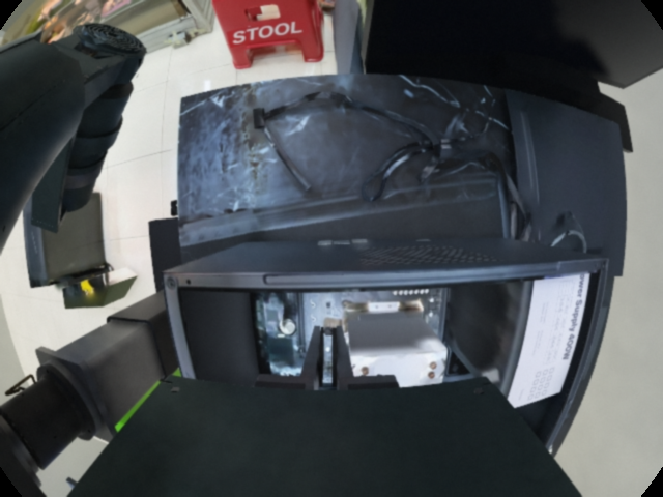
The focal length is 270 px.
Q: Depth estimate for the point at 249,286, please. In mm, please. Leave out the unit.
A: 160
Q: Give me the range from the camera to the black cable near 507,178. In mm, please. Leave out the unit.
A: 322
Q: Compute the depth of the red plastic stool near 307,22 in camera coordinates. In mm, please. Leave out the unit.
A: 826
